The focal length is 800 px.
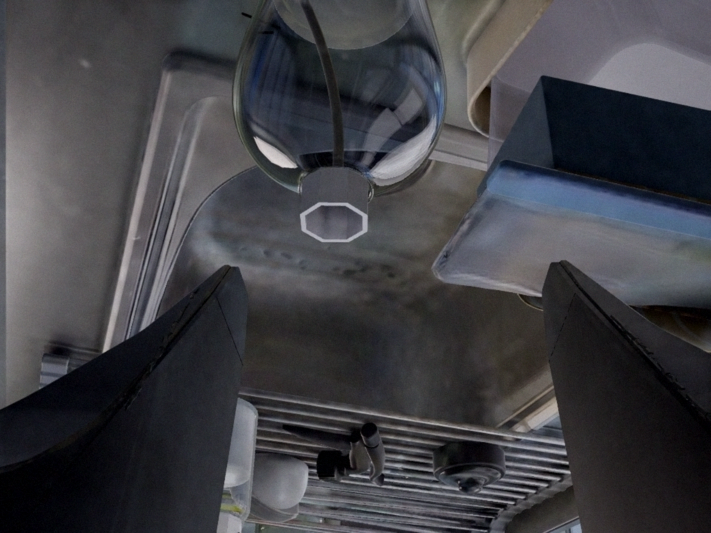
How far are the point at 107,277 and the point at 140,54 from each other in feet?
0.61

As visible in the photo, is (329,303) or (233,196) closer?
(233,196)

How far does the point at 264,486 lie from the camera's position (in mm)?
680

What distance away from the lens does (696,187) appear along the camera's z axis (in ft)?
0.79

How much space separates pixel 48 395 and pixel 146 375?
0.01m

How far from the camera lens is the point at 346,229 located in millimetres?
247

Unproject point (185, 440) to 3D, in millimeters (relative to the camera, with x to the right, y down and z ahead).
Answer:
(-24, 25, 114)

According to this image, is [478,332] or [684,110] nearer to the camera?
[684,110]

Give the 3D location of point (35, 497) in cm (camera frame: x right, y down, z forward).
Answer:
(-2.8, 2.0, 7.0)

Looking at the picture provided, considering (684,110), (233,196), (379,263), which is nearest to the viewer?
(684,110)

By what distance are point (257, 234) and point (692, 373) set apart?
67.1 cm

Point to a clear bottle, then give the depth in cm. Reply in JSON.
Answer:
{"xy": [375, 105], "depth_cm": 23.4}

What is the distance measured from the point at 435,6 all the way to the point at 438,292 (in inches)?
19.99

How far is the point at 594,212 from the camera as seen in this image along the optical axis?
8.95 inches

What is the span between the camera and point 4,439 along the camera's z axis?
0.08 metres

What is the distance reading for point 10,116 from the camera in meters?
0.36

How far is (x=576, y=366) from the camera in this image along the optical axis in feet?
0.42

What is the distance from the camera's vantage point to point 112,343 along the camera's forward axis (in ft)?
1.76
